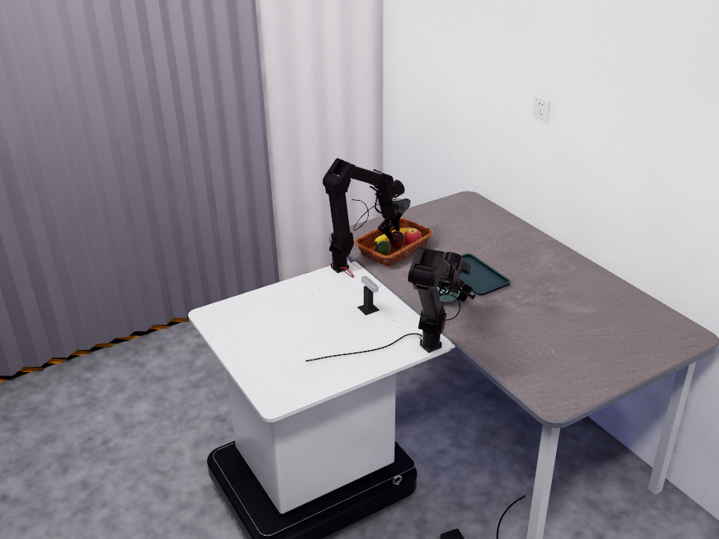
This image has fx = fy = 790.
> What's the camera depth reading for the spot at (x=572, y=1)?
2.86 meters
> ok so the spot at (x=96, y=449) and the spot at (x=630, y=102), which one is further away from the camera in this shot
the spot at (x=96, y=449)
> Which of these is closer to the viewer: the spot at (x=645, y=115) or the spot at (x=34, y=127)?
the spot at (x=645, y=115)
